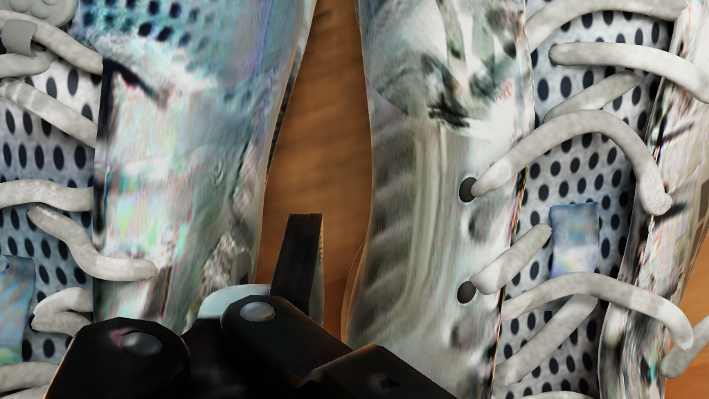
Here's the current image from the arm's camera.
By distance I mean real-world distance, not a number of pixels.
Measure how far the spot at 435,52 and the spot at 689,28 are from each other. distance from the spot at 435,52 to the spot at 689,28 is roughly 43 millimetres
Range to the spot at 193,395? The depth of the spot at 193,395 is 108 millimetres.
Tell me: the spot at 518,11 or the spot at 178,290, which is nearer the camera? Weighing the spot at 518,11 against the spot at 178,290 for camera distance, the nearer is the spot at 518,11.
